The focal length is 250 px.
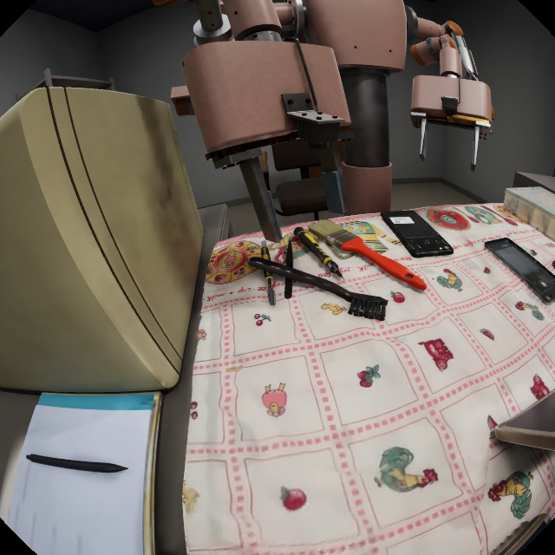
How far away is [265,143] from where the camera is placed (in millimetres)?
185

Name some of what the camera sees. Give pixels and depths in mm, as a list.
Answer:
- paint brush [351, 239]: 344 mm
- small black brush [269, 265]: 311 mm
- black pen [100, 465]: 124 mm

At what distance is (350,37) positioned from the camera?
440 millimetres

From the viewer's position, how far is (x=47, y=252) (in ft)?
0.339

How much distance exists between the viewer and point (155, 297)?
19.9cm

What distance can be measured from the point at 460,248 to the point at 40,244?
1.548ft

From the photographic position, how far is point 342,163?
0.780 m

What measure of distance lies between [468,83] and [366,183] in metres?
0.491

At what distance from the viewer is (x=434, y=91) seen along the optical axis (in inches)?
11.09

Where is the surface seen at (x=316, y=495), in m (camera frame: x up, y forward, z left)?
(-0.144, 0.122, -0.026)

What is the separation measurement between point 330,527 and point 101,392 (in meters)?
0.231

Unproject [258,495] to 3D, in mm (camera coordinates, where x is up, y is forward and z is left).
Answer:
(-147, 126, 13)

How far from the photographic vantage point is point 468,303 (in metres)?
0.228

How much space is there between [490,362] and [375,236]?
0.828ft

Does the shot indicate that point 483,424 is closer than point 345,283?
Yes

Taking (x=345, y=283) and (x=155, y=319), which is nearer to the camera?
(x=155, y=319)

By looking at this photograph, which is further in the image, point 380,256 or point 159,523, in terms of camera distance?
point 380,256

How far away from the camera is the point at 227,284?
1.062 ft
